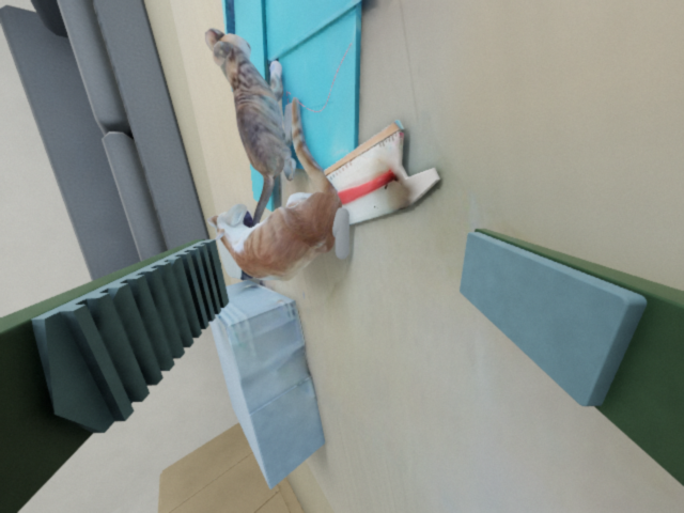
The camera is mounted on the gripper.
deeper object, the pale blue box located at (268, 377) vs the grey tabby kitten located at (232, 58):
The pale blue box
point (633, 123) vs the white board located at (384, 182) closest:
Point (633, 123)
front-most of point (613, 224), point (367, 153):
Point (613, 224)
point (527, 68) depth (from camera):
194 mm
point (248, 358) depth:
644 mm
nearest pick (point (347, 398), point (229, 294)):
Point (347, 398)
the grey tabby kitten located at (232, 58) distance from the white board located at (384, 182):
348 mm
